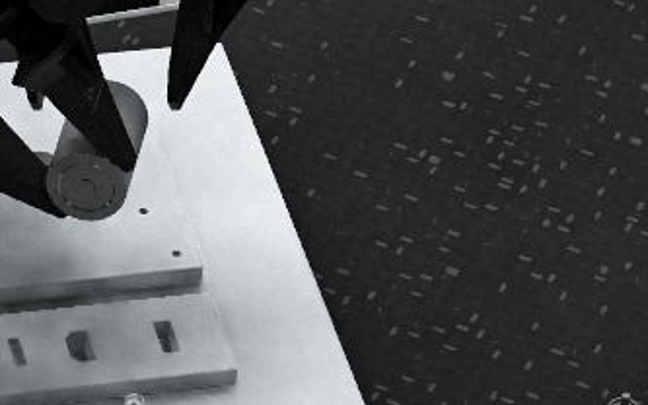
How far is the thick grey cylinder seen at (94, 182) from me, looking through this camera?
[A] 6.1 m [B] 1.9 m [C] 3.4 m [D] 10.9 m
[B] 1.9 m
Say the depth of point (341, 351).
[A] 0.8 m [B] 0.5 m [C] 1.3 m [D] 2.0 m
[D] 2.0 m
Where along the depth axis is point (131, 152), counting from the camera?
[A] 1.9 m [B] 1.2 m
[A] 1.9 m
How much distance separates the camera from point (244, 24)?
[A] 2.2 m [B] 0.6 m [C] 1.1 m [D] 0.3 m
[A] 2.2 m
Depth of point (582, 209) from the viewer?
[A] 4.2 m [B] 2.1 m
[B] 2.1 m
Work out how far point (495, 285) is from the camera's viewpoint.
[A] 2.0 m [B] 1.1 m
[A] 2.0 m
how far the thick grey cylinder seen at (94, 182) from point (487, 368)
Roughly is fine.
0.2 m
